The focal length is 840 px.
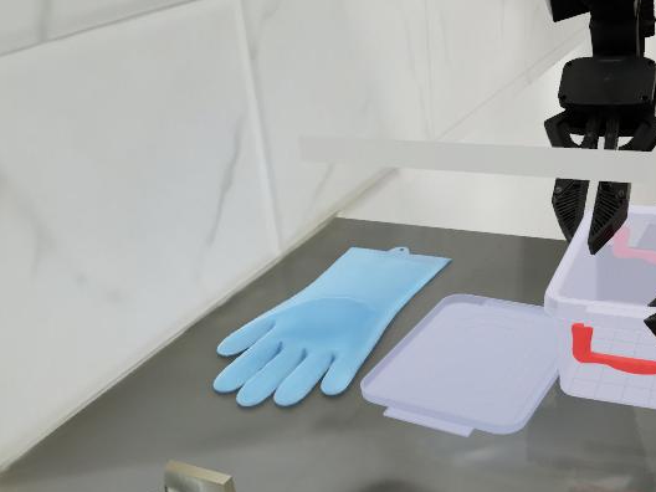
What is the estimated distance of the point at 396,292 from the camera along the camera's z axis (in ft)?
2.880

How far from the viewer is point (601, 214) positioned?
0.713 meters

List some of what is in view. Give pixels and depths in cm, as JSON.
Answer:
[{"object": "plastic box lid", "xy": [461, 367], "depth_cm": 72.9}, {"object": "blue glove", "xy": [342, 311], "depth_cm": 83.8}]

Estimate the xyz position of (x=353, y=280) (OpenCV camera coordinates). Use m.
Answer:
(0.028, 0.039, 0.918)

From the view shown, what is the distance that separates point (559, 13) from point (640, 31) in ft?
0.272

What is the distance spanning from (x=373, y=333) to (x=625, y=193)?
10.15 inches

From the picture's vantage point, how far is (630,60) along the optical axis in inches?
29.45

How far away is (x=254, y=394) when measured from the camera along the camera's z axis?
718mm

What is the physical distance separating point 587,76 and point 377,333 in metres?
0.298

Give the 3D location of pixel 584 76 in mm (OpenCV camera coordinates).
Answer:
(227, -148, 758)

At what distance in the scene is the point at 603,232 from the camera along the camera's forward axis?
27.90 inches

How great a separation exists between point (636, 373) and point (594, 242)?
149 millimetres

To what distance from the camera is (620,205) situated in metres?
0.712

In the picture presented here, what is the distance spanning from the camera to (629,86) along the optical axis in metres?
0.738

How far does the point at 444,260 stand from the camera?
93.7 centimetres
